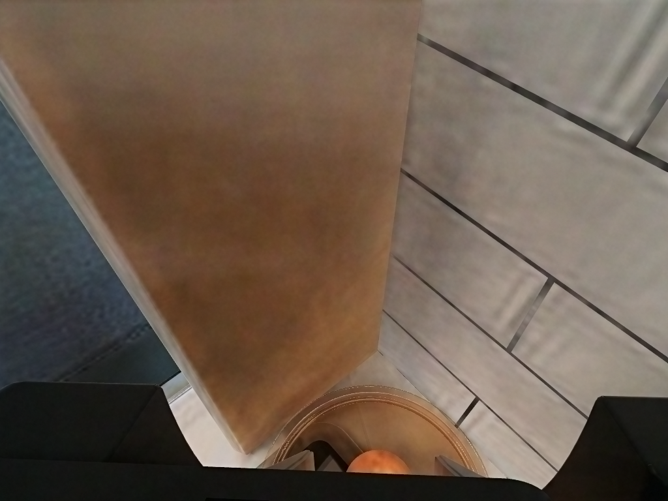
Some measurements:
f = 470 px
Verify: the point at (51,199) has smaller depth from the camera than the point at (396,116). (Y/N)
N
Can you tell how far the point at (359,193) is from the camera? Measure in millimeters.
122 millimetres.
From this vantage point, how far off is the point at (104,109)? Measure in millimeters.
67 millimetres from the camera.
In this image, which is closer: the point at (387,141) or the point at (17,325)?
Looks like the point at (387,141).
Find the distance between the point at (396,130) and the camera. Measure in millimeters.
115 millimetres, roughly.
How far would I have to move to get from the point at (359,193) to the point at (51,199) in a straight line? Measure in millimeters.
Roughly 230 millimetres.
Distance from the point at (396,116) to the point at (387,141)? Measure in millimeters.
7 millimetres
